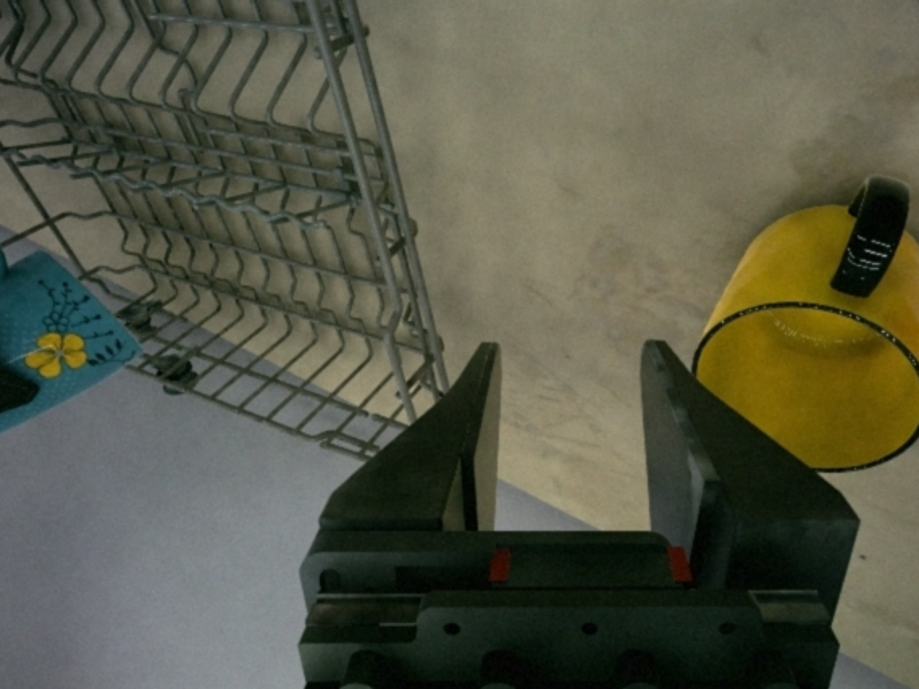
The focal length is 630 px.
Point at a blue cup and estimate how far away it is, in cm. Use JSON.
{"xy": [21, 300], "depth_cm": 35.3}
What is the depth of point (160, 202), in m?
0.53
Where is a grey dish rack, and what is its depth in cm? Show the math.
Location: (172, 381)
Opposite edges: (191, 11), (191, 395)
Apparent size = 395 - 11 = 384 px
Actual size ≈ 28.1 cm
Distance from the camera = focal length · actual size / apparent size = 630 · 28.1 / 384 = 46.1 cm
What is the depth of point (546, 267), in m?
0.39
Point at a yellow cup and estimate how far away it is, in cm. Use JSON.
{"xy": [850, 299], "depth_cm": 22.4}
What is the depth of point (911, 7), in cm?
22.9
